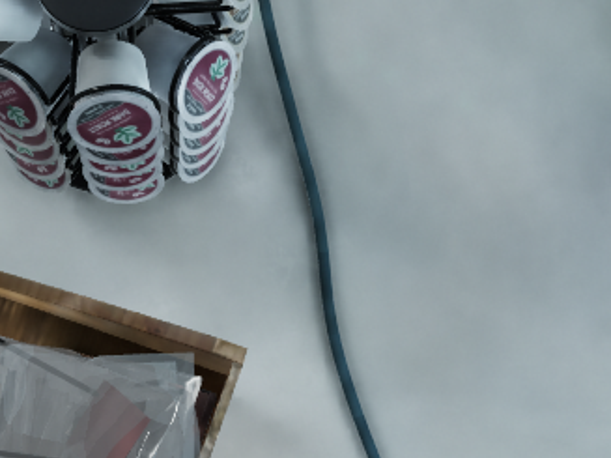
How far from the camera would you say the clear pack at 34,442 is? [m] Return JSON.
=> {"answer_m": 0.94}
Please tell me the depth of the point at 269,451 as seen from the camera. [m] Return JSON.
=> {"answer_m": 1.30}
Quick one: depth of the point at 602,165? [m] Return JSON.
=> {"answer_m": 1.34}
